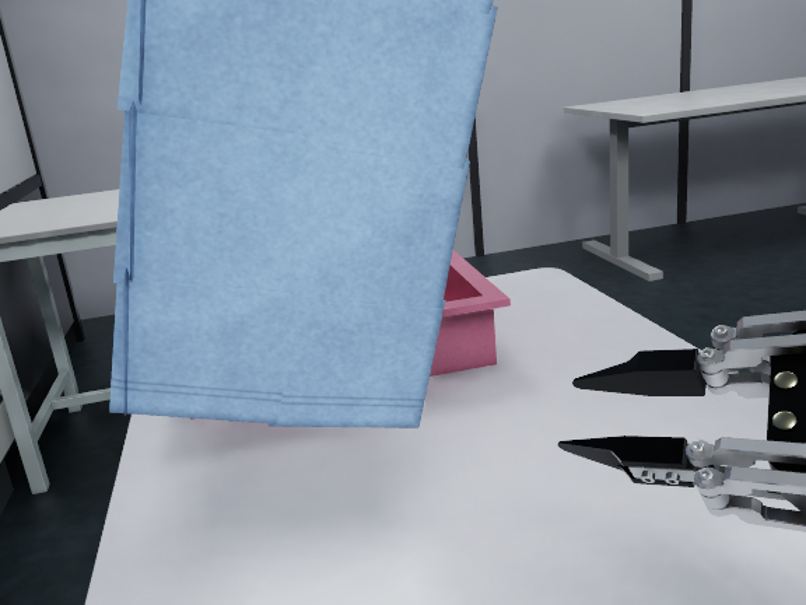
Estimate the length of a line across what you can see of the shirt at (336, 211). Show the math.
Actual span ≈ 16.4 cm
Opposite edges: (119, 206), (458, 215)
Apparent span = √((458 - 119)² + (215 - 206)²) = 339 px
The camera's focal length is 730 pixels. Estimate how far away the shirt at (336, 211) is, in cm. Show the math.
Distance = focal length × actual span / apparent span = 730 × 16.4 / 339 = 35.3 cm
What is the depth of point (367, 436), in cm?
66.7
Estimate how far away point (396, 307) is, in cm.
38.3
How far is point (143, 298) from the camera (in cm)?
35.2
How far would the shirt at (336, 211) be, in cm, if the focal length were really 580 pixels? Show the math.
Distance = focal length × actual span / apparent span = 580 × 16.4 / 339 = 28.1 cm
